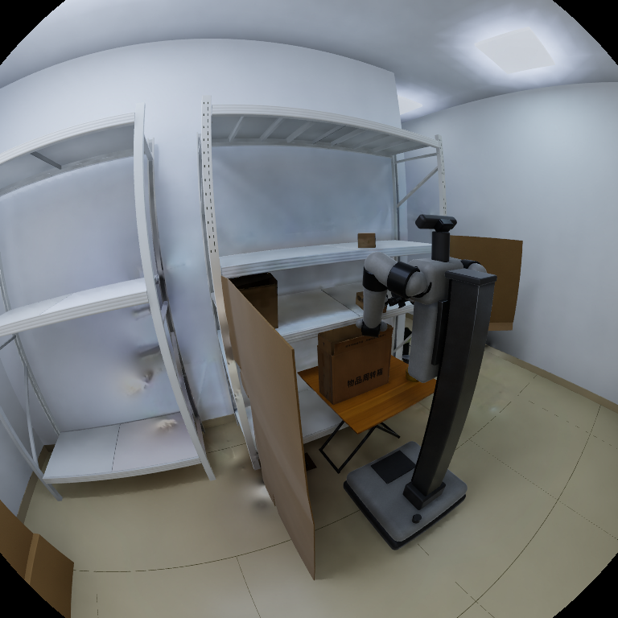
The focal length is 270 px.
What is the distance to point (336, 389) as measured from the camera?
1212mm

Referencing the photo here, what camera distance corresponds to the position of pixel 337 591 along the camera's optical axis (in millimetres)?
706

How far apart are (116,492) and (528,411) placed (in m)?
3.04

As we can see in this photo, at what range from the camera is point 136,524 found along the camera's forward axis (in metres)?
0.95

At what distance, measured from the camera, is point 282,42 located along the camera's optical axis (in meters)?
1.26

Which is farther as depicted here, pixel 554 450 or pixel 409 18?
pixel 554 450

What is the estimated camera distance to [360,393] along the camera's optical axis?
1292 millimetres

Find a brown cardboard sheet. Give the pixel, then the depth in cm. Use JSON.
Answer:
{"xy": [282, 482], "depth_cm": 84.1}

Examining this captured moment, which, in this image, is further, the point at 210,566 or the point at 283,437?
the point at 210,566

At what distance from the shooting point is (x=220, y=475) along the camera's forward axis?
4.566 feet

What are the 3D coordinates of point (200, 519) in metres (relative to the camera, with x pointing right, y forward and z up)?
(-0.584, 1.071, -1.136)

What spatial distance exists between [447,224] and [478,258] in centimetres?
122.8

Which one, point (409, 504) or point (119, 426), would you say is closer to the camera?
point (409, 504)

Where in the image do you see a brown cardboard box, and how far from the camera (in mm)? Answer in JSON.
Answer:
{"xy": [354, 365], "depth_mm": 1221}

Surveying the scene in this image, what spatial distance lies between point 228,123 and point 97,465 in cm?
205.1

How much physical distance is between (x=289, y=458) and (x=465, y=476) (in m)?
1.31

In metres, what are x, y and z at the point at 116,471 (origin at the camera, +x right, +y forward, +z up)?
(-1.090, 1.063, -0.921)

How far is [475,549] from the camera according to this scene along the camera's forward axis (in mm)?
754

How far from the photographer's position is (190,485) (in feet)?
4.24
